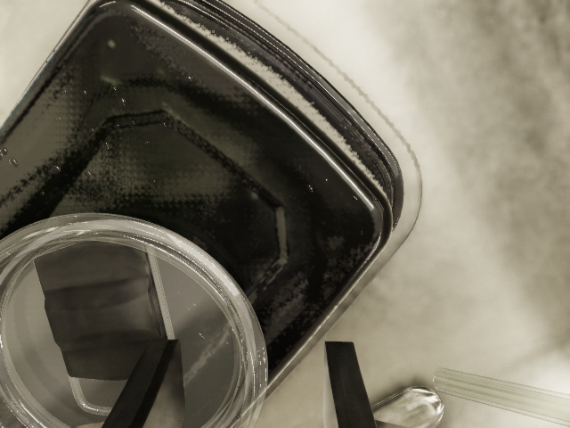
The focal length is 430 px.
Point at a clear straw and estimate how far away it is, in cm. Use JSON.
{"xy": [532, 401], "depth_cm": 15.4}
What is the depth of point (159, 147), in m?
0.124
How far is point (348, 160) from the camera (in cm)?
12.5
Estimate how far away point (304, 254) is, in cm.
12.9
